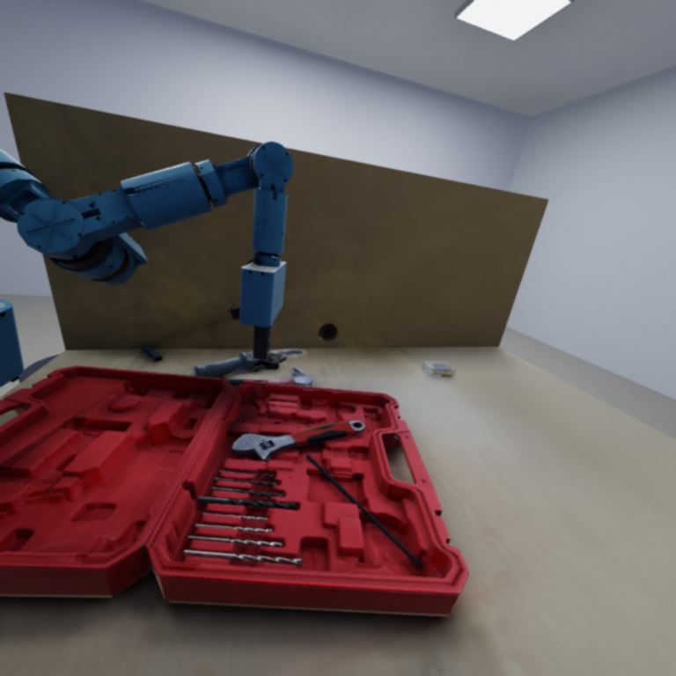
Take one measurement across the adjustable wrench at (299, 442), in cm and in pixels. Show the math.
Real size ≈ 16.8 cm
Edges: (232, 451), (352, 435)
Size in the image = √((352 - 232)² + (451 - 435)²) = 121 px
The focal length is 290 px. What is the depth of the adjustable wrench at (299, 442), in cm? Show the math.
Distance = focal length × real size / size in the image = 290 × 16.8 / 121 = 40.3 cm
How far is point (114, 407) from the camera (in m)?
0.414
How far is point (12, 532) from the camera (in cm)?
26.3
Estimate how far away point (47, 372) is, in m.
0.543
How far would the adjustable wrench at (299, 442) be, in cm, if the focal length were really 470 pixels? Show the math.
Distance = focal length × real size / size in the image = 470 × 16.8 / 121 = 65.3 cm
